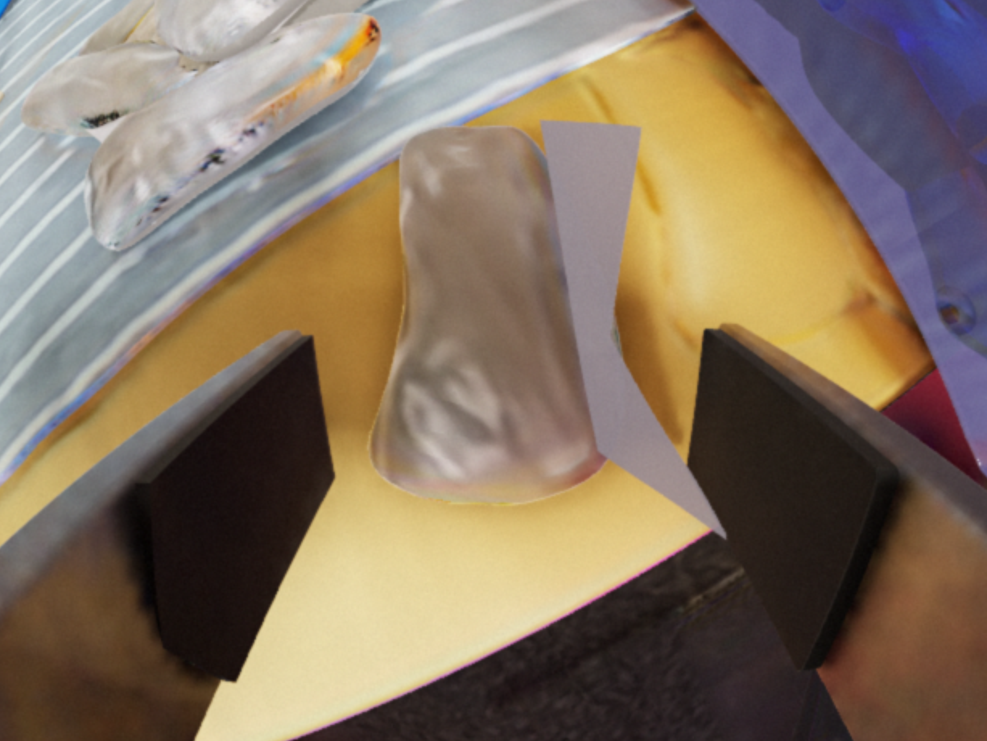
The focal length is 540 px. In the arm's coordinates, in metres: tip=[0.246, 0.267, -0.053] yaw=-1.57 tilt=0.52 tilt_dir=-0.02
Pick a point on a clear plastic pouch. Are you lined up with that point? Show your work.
Clear plastic pouch: at (535, 335)
Spot straight below the gripper: (511, 410)
Error right in the image ≈ 0.005 m
Error up in the image ≈ 0.014 m
Image right, in the arm's axes = (cos(yaw), sin(yaw)) = (cos(-1.57), sin(-1.57)) = (0.001, -1.000)
Image up, in the arm's axes = (-sin(yaw), cos(yaw)) = (1.000, 0.001)
Move = error right * image right + error up * image up = 0.005 * (0.001, -1.000) + 0.014 * (1.000, 0.001) = (0.014, -0.005) m
Target = tip + move = (0.246, 0.267) + (0.014, -0.005) = (0.260, 0.262) m
Distance to move = sqrt(0.014^2 + (-0.005)^2) = 0.015 m
Lined up (within 0.02 m)? 0.015 < 0.02, so yes
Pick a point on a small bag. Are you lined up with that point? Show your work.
Small bag: at (89, 97)
Spot straight below the gripper: (511, 410)
Error right in the image ≈ -0.114 m
Error up in the image ≈ 0.087 m
Image right, in the arm's axes = (cos(yaw), sin(yaw)) = (cos(-1.57), sin(-1.57)) = (0.001, -1.000)
Image up, in the arm's axes = (-sin(yaw), cos(yaw)) = (1.000, 0.001)
Move = error right * image right + error up * image up = -0.114 * (0.001, -1.000) + 0.087 * (1.000, 0.001) = (0.087, 0.114) m
Target = tip + move = (0.246, 0.267) + (0.087, 0.114) = (0.333, 0.381) m
Distance to move = sqrt(0.087^2 + 0.114^2) = 0.143 m
Lined up (within 0.02 m)? 0.143 >= 0.02, so no
